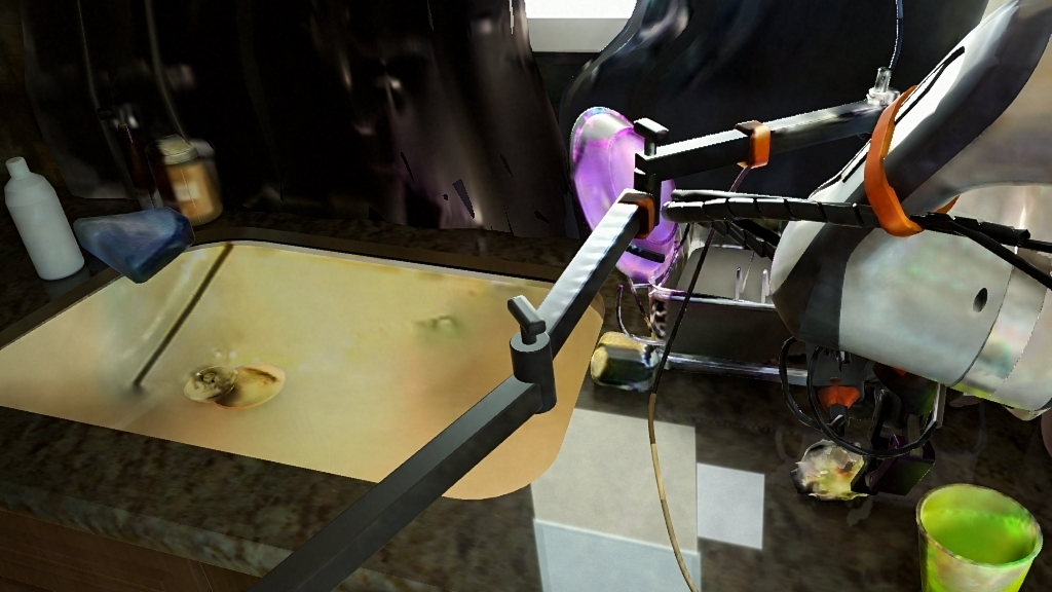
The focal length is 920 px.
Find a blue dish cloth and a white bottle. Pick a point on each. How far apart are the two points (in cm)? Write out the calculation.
Blue dish cloth: pixel (158, 243), depth ≈ 129.5 cm
White bottle: pixel (47, 242), depth ≈ 128.8 cm
Offset across the image ≈ 15.3 cm
Depth offset = 129.5 − 128.8 = 0.7 cm
Total distance = √(offset across the image² + depth offset²) = √(15.3² + 0.7²) = 15.3 cm
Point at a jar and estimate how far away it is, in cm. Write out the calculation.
Location: (198, 193)
Edge pixels: (162, 137), (202, 223)
Apparent span = √((202 − 162)² + (223 − 137)²) = 95 px
Actual span ≈ 14.3 cm
Depth = focal length × actual span ÷ apparent span = 920 × 14.3 ÷ 95 = 138.5 cm
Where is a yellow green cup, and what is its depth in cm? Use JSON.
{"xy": [964, 521], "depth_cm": 70.7}
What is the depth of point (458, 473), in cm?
49.7
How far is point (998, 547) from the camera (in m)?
0.698
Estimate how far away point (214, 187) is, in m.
1.420
